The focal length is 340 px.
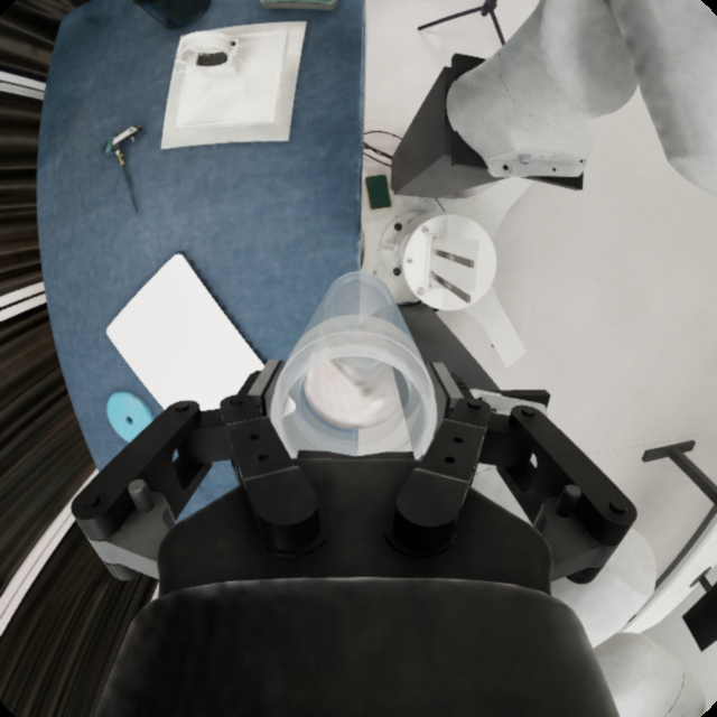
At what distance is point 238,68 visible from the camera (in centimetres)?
31.3

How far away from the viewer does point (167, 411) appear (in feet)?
0.326

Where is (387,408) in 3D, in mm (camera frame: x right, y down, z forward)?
(14, 25, 172)

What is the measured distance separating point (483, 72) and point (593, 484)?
39.0 cm

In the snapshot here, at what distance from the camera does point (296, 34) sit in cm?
31.2

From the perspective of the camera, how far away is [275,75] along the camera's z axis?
0.337m

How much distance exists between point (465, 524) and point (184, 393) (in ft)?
1.740

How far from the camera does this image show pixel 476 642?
0.021 m

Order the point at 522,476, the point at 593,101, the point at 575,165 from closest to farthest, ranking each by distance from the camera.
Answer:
the point at 522,476, the point at 593,101, the point at 575,165

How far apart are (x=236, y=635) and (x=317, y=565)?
36mm

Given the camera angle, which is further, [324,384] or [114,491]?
[324,384]

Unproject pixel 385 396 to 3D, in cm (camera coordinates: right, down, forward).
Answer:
(1.5, 2.0, 18.4)

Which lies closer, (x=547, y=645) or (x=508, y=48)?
(x=547, y=645)

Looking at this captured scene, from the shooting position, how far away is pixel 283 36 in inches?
12.27

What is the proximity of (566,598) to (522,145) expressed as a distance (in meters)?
0.436

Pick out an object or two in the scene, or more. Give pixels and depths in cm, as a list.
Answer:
- clear cylinder [352, 319]: 13.6 cm
- square plate [241, 71]: 31.5 cm

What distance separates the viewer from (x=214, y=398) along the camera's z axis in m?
0.501

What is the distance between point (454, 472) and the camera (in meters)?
0.071
